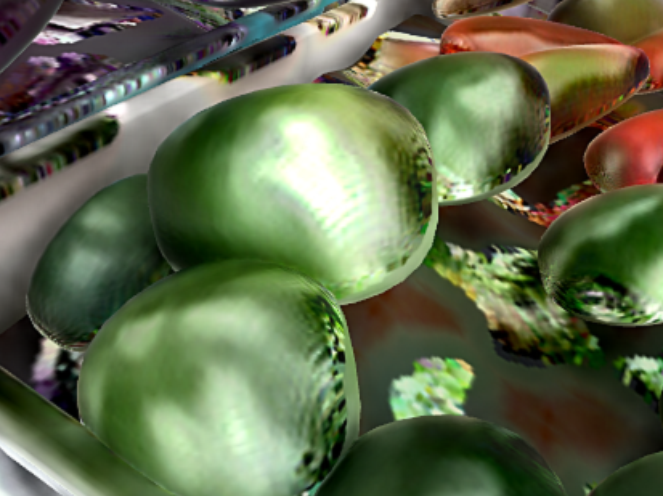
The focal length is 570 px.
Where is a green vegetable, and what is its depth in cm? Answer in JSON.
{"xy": [288, 158], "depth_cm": 13.1}
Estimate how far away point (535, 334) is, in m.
0.228
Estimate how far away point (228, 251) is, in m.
0.139
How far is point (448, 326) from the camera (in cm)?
21.5
